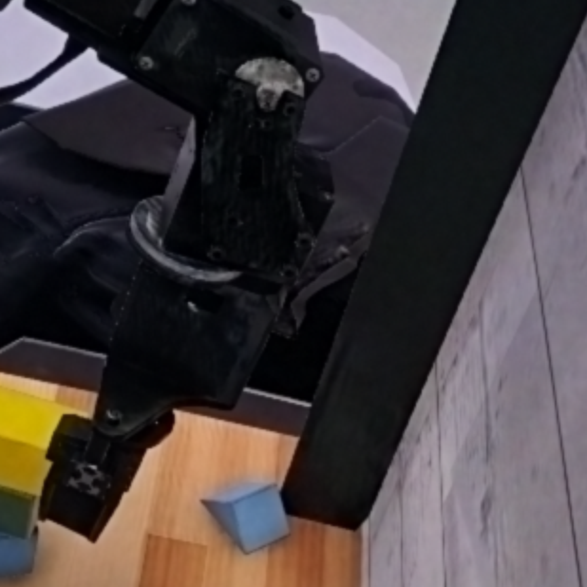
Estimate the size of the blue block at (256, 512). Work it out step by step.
Actual size: about 3.2 cm
Edges: (222, 527), (282, 501)
Size in pixels = sqrt((282 - 222)^2 + (527 - 501)^2) = 65 px
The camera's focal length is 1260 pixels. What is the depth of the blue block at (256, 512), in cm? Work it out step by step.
Distance from the camera = focal length * actual size / size in pixels = 1260 * 3.2 / 65 = 62.0 cm
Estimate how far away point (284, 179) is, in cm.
36.0
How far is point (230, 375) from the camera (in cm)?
40.8
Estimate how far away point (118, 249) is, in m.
0.75
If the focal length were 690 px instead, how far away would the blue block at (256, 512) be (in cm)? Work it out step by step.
Distance from the camera = focal length * actual size / size in pixels = 690 * 3.2 / 65 = 34.0 cm
